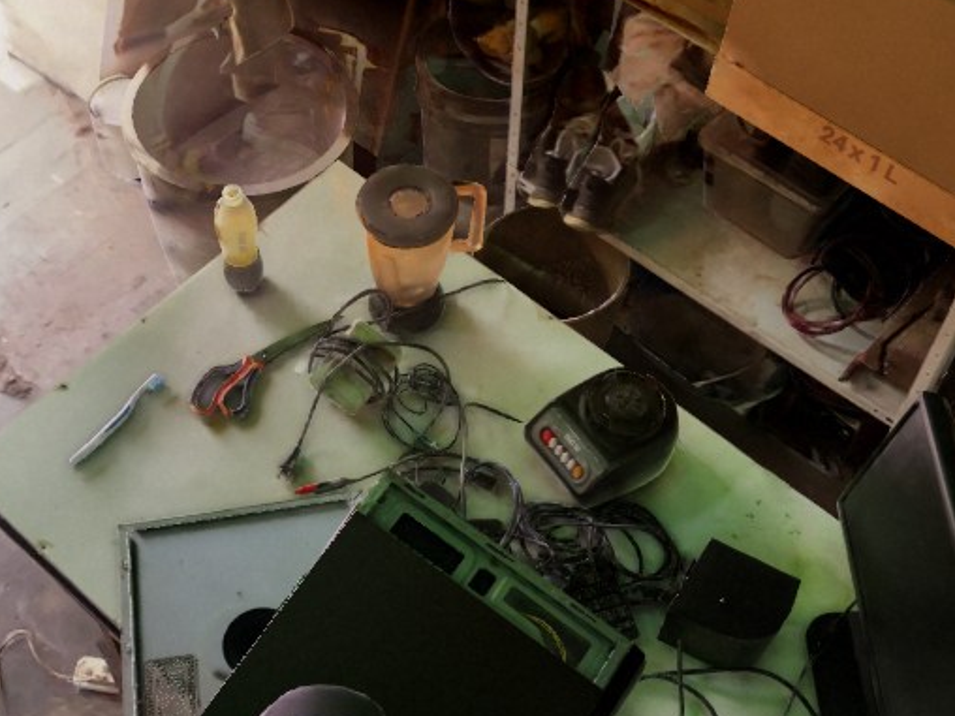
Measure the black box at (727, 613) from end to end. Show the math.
True span ≈ 15.1 cm
Opposite edges: (703, 663), (755, 558)
Apparent span = √((755 − 703)² + (663 − 558)²) = 117 px
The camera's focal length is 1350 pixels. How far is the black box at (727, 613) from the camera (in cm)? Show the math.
Distance from the camera = focal length × true span ÷ apparent span = 1350 × 15.1 ÷ 117 = 174.2 cm
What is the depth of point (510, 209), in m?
2.809
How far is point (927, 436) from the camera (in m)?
1.521
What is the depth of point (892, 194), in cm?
202.4
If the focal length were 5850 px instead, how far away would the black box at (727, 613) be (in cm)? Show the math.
Distance from the camera = focal length × true span ÷ apparent span = 5850 × 15.1 ÷ 117 = 755.0 cm
